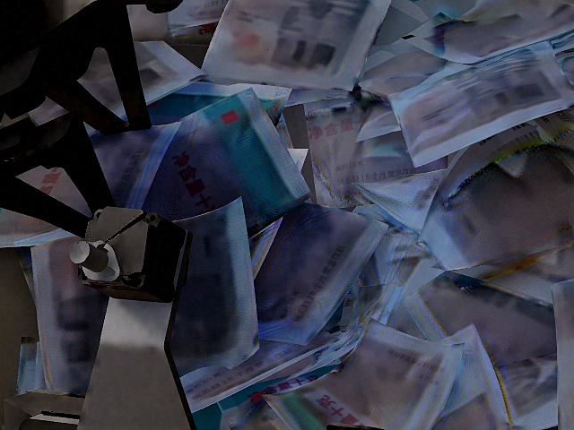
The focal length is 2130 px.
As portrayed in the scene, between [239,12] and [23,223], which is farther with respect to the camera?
[239,12]

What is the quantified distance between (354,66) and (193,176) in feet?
0.34

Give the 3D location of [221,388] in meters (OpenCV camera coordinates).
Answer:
(-0.029, 0.077, 0.942)

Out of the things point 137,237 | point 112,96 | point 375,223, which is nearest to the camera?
point 137,237

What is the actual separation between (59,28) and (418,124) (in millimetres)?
173

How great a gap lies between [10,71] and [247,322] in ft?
0.51

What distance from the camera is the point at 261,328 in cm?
96.5

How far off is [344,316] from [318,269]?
0.03 m

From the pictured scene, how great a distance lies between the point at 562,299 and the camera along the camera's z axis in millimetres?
926

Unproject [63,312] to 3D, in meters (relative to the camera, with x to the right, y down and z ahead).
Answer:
(-0.103, 0.045, 0.984)

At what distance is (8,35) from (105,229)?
28.8 centimetres

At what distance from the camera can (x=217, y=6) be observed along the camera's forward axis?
3.624 feet

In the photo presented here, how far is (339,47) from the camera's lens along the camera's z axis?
106.3 cm

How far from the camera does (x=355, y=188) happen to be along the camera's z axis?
3.369 feet

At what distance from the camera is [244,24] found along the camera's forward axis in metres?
1.08

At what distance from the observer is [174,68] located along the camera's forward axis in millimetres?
1078

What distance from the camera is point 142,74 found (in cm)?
107.4

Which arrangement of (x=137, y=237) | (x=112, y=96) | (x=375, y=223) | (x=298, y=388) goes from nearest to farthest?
(x=137, y=237) < (x=298, y=388) < (x=375, y=223) < (x=112, y=96)

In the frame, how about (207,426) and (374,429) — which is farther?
(207,426)

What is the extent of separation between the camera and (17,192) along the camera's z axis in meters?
0.97

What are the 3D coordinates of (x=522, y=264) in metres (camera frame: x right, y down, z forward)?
(0.106, 0.022, 0.954)

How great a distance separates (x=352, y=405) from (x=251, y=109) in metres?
0.18

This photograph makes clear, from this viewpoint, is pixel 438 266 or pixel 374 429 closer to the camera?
pixel 374 429
